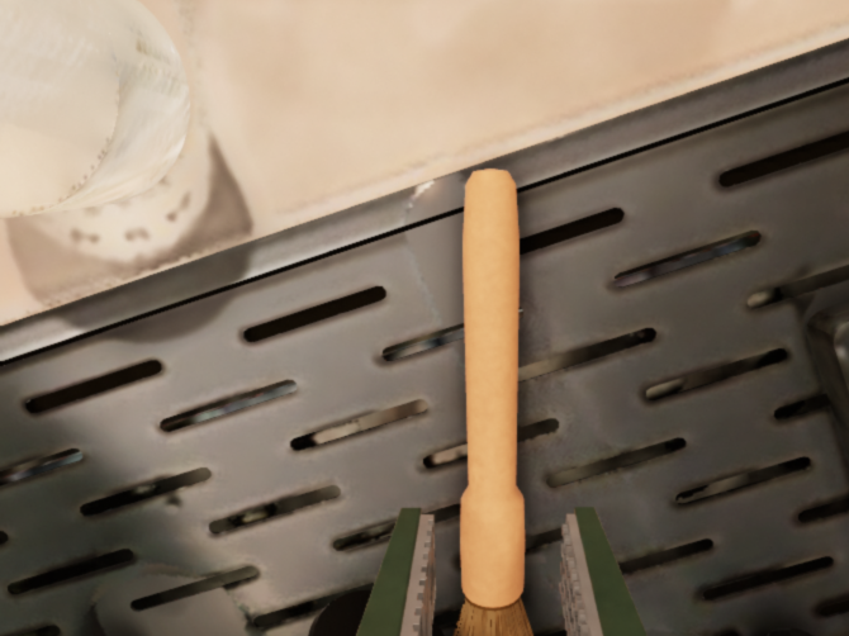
Give me the in-plane correction for aiming the gripper at the wooden brush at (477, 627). Measure in centimetres. Tell me briefly.
Move the gripper 0.5 centimetres left and 4.8 centimetres down.
How much left-right adjustment before the fingers are lined up with pixel (781, 103) in centimetres? Tell me briefly.
That's 7.8 centimetres right.
How far is it, along the gripper's heading, from the fingertips to the wooden brush in centimetres? Tell me briefly.
3.2 centimetres or so.
Forward distance along the tool axis, fingertips to pixel (781, 103) in centimetres? Tell me briefly.
6.5 centimetres forward.
Please tell me the depth of pixel (796, 450) as seen from the camera. Measure in centimetres. Tell me briefly.
Maybe 20.8 centimetres.
Where's pixel (843, 178) relative to the claw, left or right? Tell me briefly.
Easy: right.
